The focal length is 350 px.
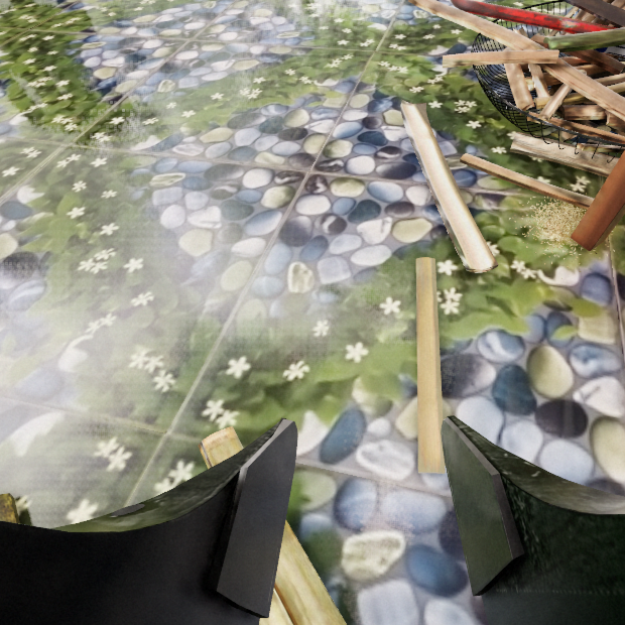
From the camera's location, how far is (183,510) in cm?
6.9

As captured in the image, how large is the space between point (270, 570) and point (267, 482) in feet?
0.097

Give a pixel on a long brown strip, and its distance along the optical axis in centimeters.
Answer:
[613, 99], 45.6 centimeters

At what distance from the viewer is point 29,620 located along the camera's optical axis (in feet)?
0.125

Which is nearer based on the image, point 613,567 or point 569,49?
point 613,567

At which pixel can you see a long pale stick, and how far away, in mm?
[430,150], 526 mm

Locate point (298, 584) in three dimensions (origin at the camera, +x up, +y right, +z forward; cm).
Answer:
(-18.3, -0.7, 20.3)

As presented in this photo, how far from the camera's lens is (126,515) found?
69 millimetres

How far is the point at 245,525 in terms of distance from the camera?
8.5cm

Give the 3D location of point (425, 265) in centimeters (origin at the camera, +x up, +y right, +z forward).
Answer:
(4.4, 13.5, 38.5)

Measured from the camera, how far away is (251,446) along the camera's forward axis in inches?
4.39

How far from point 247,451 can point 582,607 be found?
92mm

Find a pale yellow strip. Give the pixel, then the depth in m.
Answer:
(427,310), 0.344 m

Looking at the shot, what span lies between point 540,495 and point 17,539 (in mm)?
79

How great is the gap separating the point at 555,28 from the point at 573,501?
32.47 inches

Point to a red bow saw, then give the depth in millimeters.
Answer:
[550,22], 602 millimeters

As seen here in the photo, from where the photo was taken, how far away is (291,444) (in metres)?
0.135

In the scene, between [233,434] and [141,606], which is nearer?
[141,606]

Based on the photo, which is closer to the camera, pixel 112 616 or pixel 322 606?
pixel 112 616

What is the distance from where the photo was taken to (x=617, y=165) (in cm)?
30.6

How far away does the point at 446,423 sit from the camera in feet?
0.406
